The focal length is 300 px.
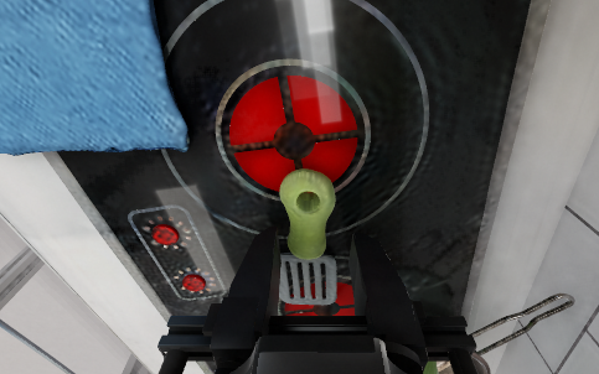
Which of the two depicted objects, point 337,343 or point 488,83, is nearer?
point 337,343

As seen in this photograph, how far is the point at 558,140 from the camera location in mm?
120

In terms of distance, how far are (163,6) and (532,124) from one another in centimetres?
14.4

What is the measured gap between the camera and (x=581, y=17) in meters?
0.10

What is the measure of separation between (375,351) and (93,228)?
151 mm

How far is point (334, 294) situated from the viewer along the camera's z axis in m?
0.17

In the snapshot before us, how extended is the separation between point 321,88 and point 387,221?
7.2 cm

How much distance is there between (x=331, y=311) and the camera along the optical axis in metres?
0.18

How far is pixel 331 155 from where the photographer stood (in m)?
0.12

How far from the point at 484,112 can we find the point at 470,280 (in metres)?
0.10

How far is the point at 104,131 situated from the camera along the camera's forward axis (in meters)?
0.11

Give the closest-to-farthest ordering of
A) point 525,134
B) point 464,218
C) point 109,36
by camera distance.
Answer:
point 109,36, point 525,134, point 464,218

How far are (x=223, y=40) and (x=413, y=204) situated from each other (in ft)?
0.34

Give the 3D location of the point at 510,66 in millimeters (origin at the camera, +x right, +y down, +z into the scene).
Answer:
(76, -43, 101)

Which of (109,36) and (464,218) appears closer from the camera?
(109,36)

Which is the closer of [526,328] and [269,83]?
[269,83]

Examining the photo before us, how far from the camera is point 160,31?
3.96 inches

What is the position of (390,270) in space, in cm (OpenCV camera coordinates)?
(3.4, 3.1, 10.5)

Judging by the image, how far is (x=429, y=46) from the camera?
0.325 feet

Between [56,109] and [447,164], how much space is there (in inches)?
5.87

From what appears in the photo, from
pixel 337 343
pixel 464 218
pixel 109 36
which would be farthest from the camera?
pixel 464 218

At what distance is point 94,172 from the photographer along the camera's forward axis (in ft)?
0.43

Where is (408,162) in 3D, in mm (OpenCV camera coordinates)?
(48, -10, 124)
